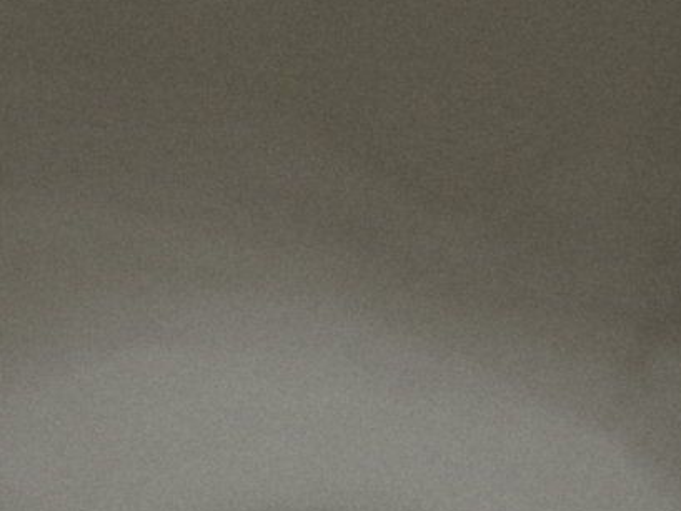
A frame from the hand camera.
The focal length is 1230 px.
What's the distance from my viewpoint to the spot at pixel [398, 451]?
A. 10 cm B. 14 cm
A

distance the spot at pixel [327, 147] and the spot at pixel [40, 127]
A. 2 cm B. 3 cm
A

Quick one: depth of the spot at pixel [40, 127]?
A. 28 cm B. 15 cm C. 8 cm
C

How far from the spot at pixel [398, 451] is the spot at pixel [385, 243]? Round it.
2 cm.

